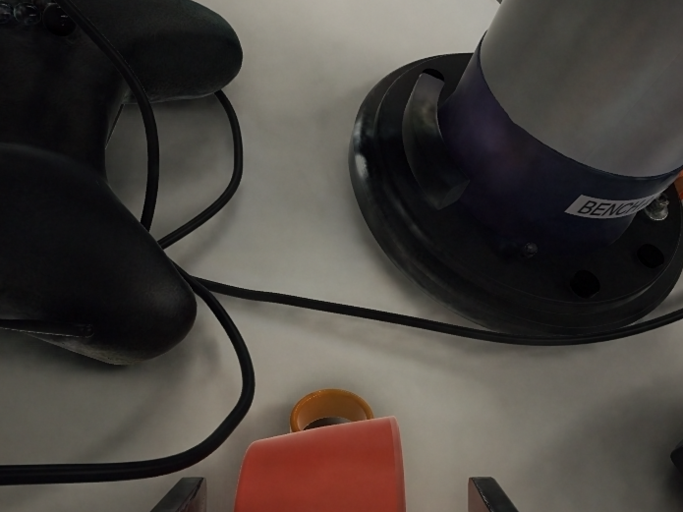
Taking depth into account, what's the distance between the surface at <97, 167> and the surface at <635, 303>? Answer in millimetres.
About 211 mm.

Distance of the surface at <366, 254> from the lens? Answer in millimetres.
About 239 mm.

How far is the surface at <61, 201> from where the picture was taken? Answer in millimetres.
About 168 mm.

Under 100 mm from the camera, the surface at <3, 284>?
No.

Who's farther from the camera here, the surface at <348, 49> or the surface at <97, 167>?
The surface at <348, 49>.

